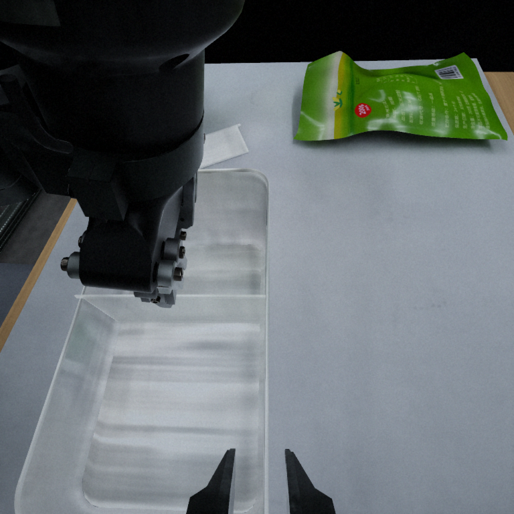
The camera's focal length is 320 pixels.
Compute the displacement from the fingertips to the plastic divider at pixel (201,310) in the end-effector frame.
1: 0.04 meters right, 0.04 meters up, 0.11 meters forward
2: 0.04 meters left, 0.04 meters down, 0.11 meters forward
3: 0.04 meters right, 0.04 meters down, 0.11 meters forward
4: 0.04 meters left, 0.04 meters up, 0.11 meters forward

4: 0.04 meters left, 0.04 meters up, 0.11 meters forward

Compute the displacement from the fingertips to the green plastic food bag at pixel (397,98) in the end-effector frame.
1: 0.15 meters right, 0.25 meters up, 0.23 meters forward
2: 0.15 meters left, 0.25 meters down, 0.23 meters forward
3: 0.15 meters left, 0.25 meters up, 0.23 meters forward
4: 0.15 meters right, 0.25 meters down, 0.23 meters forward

1: 0.15 meters right, 0.25 meters up, 0.23 meters forward

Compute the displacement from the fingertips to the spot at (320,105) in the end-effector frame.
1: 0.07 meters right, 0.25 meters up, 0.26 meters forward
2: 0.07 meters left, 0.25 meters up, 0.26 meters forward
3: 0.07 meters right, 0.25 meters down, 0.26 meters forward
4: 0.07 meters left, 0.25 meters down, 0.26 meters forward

1: 0.07 meters right, 0.25 meters up, 0.26 meters forward

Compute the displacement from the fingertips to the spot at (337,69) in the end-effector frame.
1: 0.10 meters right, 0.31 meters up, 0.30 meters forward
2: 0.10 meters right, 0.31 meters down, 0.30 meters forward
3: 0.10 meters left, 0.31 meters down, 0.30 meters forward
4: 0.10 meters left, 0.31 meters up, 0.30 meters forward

1: 0.10 meters right, 0.31 meters up, 0.30 meters forward

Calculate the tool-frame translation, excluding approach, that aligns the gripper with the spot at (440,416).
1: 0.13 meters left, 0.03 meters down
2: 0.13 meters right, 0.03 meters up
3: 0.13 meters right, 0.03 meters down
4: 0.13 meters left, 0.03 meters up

3: 0.13 meters right, 0.03 meters down

